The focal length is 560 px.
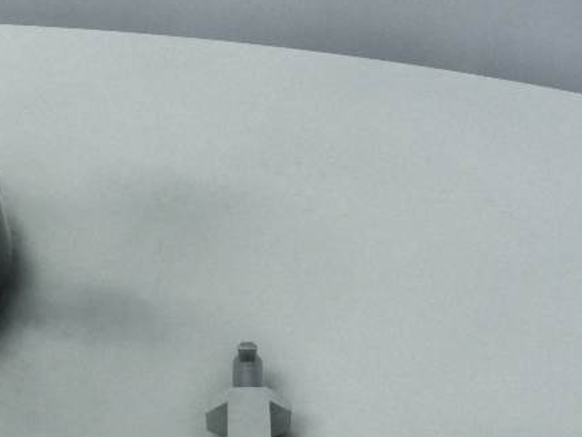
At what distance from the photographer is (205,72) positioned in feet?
1.30

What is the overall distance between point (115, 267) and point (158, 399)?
72 millimetres

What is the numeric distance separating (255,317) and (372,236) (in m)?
0.07

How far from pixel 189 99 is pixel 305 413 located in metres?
0.24

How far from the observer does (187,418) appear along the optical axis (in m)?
0.18

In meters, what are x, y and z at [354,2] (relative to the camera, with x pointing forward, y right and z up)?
(0.426, 0.054, 0.174)

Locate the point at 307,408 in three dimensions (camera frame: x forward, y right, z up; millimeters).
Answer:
(183, 6, -65)

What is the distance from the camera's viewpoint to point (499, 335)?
0.21 meters

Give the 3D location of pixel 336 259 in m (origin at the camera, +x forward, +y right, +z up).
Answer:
(0.242, 0.020, -0.018)

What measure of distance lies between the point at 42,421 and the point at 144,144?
0.599 feet

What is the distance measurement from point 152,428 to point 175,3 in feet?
1.30

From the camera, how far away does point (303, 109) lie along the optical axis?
35.2 centimetres

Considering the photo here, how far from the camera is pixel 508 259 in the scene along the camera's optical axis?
0.24 m

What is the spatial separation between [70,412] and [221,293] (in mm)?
78

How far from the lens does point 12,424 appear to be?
0.17 metres

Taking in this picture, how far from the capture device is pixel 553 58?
40.8 centimetres

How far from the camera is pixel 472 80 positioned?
0.40 m

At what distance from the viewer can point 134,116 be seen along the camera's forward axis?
339mm
